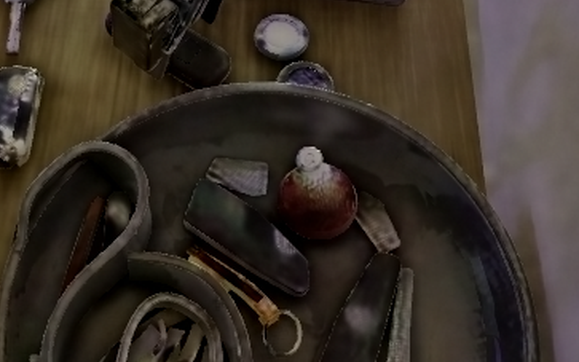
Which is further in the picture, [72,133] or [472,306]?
[72,133]

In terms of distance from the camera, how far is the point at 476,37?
52.4 cm

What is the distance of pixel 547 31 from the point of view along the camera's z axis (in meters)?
0.420

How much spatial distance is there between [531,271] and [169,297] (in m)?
0.196

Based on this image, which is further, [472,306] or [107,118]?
[107,118]

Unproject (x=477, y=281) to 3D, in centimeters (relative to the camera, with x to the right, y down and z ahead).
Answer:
(10.2, 5.5, 42.6)

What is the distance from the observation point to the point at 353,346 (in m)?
0.408

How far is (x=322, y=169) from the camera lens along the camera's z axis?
432 millimetres

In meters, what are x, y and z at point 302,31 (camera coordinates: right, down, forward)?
(0.008, -0.102, 0.508)

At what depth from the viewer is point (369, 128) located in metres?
0.445

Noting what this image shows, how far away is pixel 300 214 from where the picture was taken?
0.422 meters

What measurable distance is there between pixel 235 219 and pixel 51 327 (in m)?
0.120

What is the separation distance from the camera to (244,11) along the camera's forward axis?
52.0cm

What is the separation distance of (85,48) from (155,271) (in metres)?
0.175

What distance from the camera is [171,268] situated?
395 millimetres

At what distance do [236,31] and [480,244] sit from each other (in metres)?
0.216
